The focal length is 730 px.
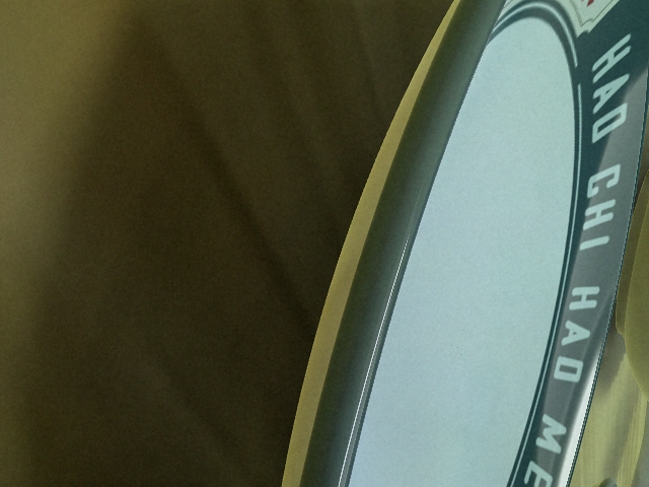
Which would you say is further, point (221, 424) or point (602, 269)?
point (602, 269)

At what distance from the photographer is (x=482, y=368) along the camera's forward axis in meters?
0.175

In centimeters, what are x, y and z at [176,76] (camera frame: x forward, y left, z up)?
(8.3, 1.7, 1.9)

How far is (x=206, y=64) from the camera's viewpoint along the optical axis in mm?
87

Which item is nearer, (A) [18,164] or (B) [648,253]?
(A) [18,164]

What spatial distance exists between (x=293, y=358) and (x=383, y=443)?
0.89 inches

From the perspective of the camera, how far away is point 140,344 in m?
0.086

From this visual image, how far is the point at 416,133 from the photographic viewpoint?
0.065 meters

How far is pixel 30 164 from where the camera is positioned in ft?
0.225

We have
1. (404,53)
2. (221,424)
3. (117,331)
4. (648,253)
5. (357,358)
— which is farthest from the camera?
(648,253)

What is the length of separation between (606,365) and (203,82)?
0.434 m

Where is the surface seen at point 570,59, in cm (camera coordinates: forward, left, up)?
(16.0, -5.4, 4.0)

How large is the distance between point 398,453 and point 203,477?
1.69 inches

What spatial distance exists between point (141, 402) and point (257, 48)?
0.047m

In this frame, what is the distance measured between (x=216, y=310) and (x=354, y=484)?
0.038 metres

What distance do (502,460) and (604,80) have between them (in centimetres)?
10.2

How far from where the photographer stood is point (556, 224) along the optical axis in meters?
0.196

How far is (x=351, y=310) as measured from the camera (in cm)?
6.2

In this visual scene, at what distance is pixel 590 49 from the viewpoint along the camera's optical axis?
0.540 feet

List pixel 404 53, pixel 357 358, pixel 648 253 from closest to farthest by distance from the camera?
pixel 357 358, pixel 404 53, pixel 648 253

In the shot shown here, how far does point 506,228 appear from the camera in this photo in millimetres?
167

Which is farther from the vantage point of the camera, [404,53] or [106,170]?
[404,53]

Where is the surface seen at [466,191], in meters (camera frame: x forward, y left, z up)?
(0.135, -0.026, 0.010)
